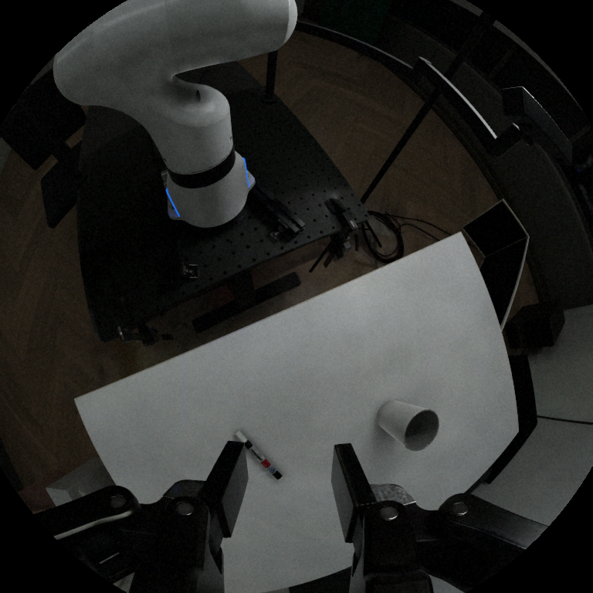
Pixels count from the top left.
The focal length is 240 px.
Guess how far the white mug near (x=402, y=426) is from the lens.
approximately 346 millimetres

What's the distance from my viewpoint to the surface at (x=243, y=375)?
approximately 442 millimetres

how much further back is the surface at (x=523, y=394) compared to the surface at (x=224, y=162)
approximately 431 millimetres

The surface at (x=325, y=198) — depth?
approximately 490 millimetres

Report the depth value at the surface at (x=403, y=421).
approximately 352 millimetres

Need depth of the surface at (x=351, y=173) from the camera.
approximately 1441 millimetres

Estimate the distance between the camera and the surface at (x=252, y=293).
approximately 923 millimetres

